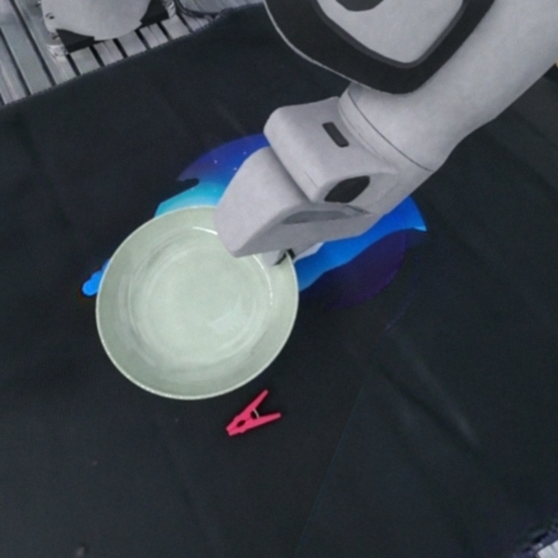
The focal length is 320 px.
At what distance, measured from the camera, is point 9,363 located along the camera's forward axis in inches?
13.89

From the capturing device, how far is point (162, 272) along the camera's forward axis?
1.156 ft

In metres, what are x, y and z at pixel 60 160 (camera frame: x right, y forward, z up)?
(-0.308, 0.445, 0.167)

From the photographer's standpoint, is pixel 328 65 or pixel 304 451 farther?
pixel 304 451

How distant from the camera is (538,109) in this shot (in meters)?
0.497

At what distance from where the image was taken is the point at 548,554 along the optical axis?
307 mm

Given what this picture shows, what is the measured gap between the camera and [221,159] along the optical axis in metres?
0.451

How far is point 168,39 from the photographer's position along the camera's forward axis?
0.550 m

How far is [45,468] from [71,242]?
25.5 centimetres

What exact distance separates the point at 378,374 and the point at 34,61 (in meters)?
0.700

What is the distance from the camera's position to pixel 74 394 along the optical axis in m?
0.344

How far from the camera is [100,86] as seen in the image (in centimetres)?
49.2

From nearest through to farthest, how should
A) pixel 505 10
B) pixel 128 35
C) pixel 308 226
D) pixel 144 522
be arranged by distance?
pixel 505 10 → pixel 308 226 → pixel 144 522 → pixel 128 35

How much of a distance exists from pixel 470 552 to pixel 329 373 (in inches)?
8.22

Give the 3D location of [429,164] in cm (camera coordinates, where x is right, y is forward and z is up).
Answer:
(10.0, 21.0, 7.6)

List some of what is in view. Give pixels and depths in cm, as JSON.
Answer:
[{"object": "pale green plate", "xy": [242, 309], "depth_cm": 33.7}, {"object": "red clamp", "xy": [250, 421], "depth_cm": 32.8}]

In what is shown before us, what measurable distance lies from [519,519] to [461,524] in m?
0.059

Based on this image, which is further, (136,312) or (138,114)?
(138,114)
